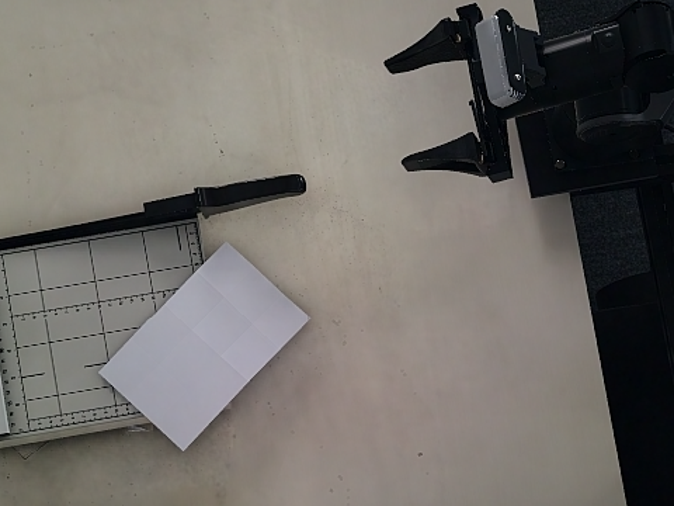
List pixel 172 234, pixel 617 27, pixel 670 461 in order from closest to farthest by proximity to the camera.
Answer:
pixel 617 27 < pixel 172 234 < pixel 670 461

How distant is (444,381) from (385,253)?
0.133 m

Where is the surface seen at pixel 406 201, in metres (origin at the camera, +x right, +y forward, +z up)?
(0.065, 2.793, 0.048)

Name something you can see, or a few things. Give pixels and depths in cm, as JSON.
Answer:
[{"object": "grey paper cutter", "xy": [52, 319], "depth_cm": 271.2}, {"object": "white paper", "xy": [233, 331], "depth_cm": 271.3}]

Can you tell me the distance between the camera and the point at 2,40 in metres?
2.822

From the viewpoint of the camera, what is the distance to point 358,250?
277.7 centimetres

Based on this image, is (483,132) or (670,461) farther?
(670,461)

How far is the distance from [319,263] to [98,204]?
0.213m

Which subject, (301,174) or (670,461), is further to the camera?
(670,461)

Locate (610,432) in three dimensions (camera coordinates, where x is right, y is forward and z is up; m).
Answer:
(0.251, 2.738, -0.164)

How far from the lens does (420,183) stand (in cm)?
279.9

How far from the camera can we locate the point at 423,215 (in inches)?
109.83

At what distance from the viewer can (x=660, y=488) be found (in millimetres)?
3300

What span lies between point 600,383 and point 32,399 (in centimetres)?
52.1

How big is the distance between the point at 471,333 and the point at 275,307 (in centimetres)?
18.4

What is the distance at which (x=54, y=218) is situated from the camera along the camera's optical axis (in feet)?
9.103

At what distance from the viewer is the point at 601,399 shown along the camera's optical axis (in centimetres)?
274.6

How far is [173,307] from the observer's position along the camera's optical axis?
106.82 inches
